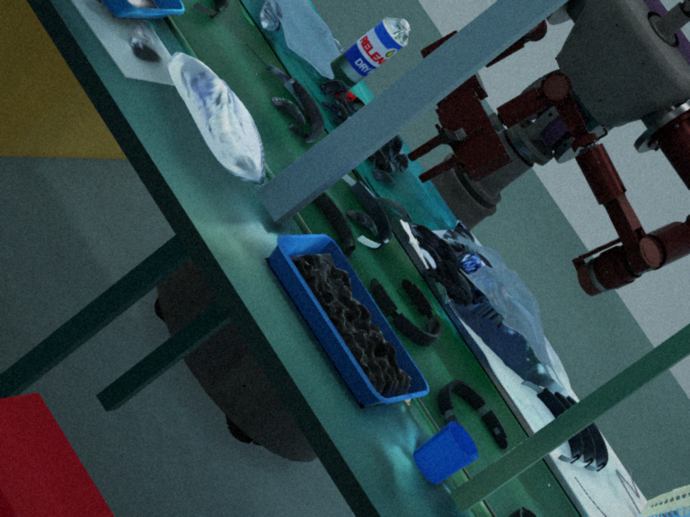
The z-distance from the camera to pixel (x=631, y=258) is 4.52 m.
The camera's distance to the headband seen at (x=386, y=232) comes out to 4.40 m.
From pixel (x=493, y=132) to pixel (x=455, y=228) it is 0.32 m.
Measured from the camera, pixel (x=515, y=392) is 4.47 m away.
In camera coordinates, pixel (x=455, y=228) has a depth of 4.74 m.
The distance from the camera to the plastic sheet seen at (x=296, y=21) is 4.70 m.
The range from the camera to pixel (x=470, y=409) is 4.25 m.
